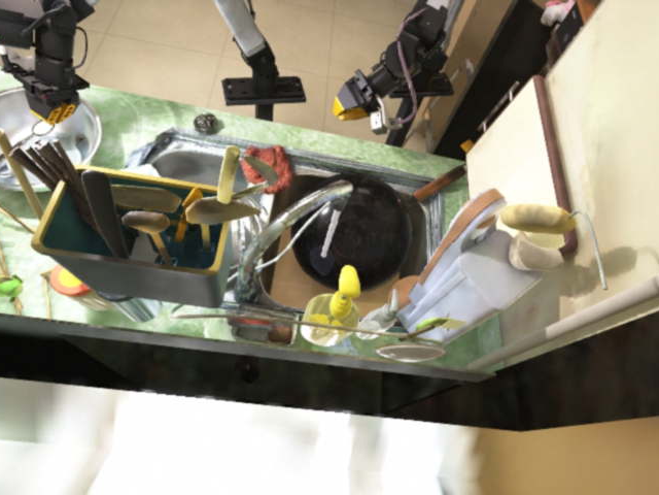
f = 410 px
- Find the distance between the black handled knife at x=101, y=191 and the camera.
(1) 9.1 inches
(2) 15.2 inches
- (2)
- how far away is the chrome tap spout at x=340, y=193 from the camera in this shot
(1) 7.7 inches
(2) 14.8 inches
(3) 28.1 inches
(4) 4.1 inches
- (3)
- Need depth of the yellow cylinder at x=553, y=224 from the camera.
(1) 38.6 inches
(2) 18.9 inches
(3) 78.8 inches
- (2)
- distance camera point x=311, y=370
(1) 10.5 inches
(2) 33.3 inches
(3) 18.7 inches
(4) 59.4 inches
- (4)
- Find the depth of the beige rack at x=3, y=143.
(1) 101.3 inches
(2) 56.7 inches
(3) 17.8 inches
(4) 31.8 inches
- (3)
